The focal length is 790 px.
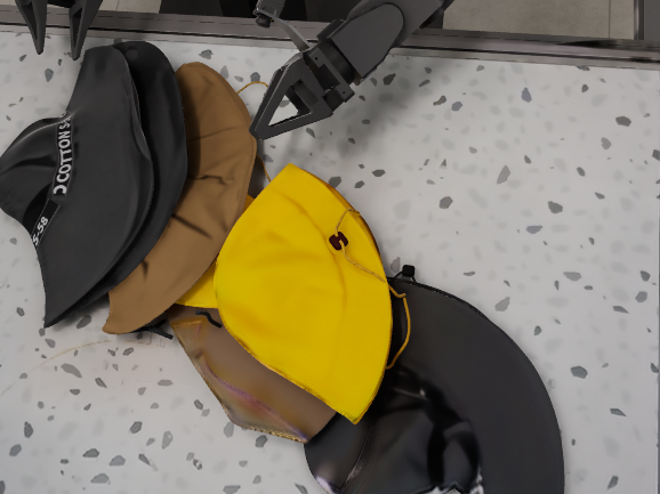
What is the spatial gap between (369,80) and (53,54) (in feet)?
1.435

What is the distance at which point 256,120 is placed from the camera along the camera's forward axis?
2.840ft

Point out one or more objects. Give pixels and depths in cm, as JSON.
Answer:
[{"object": "yellow bucket hat", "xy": [314, 256], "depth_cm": 86.5}]

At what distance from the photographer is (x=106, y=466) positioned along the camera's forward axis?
88.8cm

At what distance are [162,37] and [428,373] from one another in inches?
23.54

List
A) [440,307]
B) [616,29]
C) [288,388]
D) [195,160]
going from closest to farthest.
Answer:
[288,388]
[440,307]
[195,160]
[616,29]

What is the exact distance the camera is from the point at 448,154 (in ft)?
3.259

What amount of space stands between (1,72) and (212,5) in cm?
69.9

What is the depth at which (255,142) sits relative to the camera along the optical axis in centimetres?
96.9

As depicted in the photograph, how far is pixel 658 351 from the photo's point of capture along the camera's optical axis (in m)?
0.896

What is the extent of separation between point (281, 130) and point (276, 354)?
23.6 centimetres

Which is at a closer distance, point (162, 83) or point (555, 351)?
point (555, 351)

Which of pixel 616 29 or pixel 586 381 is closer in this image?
pixel 586 381

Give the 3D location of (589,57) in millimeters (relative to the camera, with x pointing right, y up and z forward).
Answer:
(346, 253, 1053)

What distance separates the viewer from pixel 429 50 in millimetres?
1067

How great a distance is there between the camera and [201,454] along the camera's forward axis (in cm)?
88.6

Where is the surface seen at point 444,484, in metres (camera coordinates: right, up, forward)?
(0.123, -0.255, 0.845)

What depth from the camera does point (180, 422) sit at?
35.41 inches
